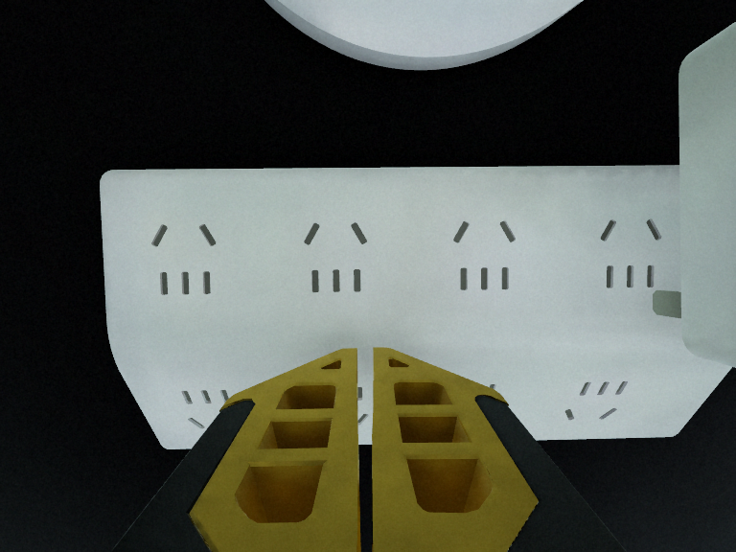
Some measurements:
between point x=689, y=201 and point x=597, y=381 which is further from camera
Point x=597, y=381.
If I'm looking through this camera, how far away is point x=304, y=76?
0.119 m.
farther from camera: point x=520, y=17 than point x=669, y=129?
No.
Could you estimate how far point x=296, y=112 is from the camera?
0.122 m.
